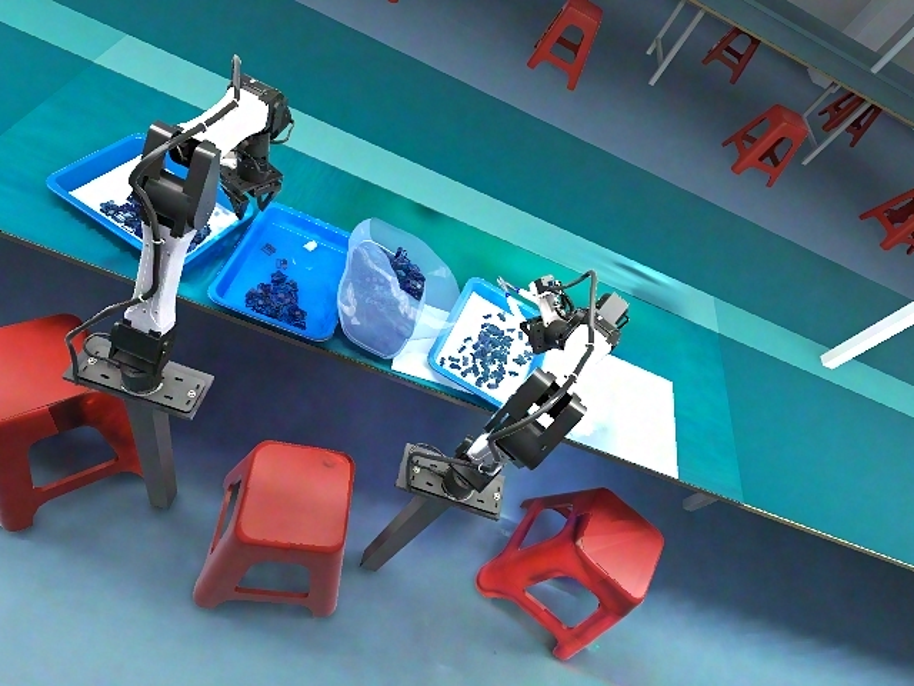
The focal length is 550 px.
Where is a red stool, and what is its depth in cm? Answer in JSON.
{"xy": [617, 560], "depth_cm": 147.8}
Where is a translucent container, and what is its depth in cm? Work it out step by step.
Location: (366, 295)
Edges: (344, 269), (455, 325)
Span in pixels = sqrt((455 - 344)^2 + (325 - 269)^2) = 124 px
True span: about 27.9 cm
Distance = focal length * true span / span in pixels = 550 * 27.9 / 124 = 123.8 cm
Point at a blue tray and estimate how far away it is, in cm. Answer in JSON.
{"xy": [319, 297], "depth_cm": 123.9}
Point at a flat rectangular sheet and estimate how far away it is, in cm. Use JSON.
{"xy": [631, 408], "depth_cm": 141.3}
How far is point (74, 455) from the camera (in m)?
1.538
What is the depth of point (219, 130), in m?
0.799
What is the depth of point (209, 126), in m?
0.786
